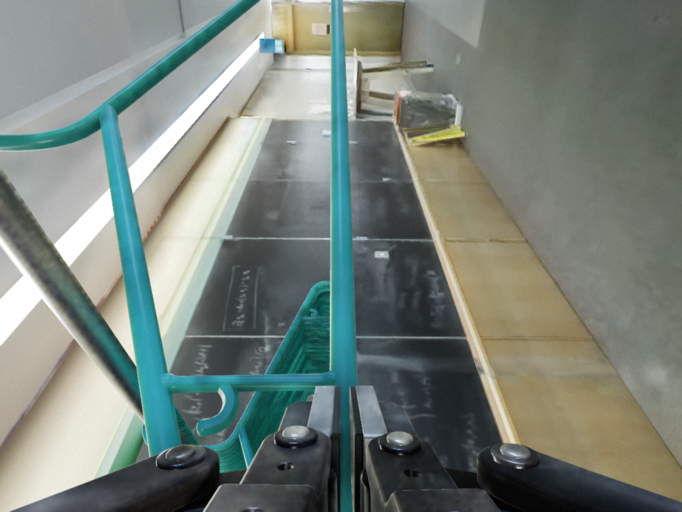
How far away from the viewer does the green hanger at column 166, row 424 sit (millimeters)? Leave out the unit.
=> 128
Is the spot at column 333, row 359 or the metal clothing rack at column 39, row 264 the nearer one?
=> spot at column 333, row 359
How far away from the viewer does the spot at column 346, row 400 sit (millimeters)? Leave out the unit.
=> 132
How far does the camera sit from the spot at column 144, row 485 (millimeters)? Leave out the unit.
=> 68
